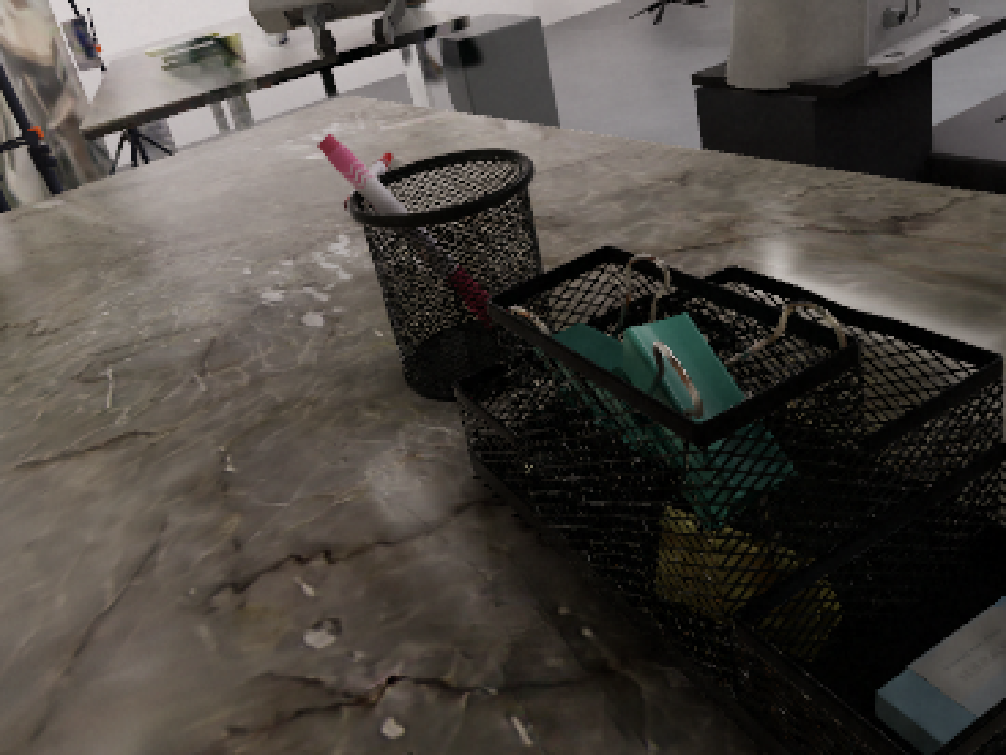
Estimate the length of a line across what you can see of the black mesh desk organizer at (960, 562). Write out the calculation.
Physical span: about 12.3 cm
Opposite edges: (667, 660), (977, 347)
Span in pixels = sqrt((977 - 667)^2 + (660 - 347)^2) = 441 px
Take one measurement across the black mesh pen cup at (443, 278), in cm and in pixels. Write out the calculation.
Physical span: about 7.7 cm
Opposite edges: (383, 299), (538, 246)
Span in pixels = sqrt((538 - 383)^2 + (299 - 246)^2) = 164 px
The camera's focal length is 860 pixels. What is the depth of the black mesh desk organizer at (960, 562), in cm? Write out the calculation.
Depth = focal length * physical span / span in pixels = 860 * 12.3 / 441 = 24.0 cm
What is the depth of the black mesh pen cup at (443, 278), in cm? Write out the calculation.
Depth = focal length * physical span / span in pixels = 860 * 7.7 / 164 = 40.4 cm
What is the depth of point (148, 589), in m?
0.338
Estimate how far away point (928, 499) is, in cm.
22.9
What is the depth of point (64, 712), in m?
0.290
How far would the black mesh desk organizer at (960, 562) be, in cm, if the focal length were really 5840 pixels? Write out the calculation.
Depth = focal length * physical span / span in pixels = 5840 * 12.3 / 441 = 162.9 cm
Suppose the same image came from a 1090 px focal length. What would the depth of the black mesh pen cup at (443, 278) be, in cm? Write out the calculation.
Depth = focal length * physical span / span in pixels = 1090 * 7.7 / 164 = 51.2 cm
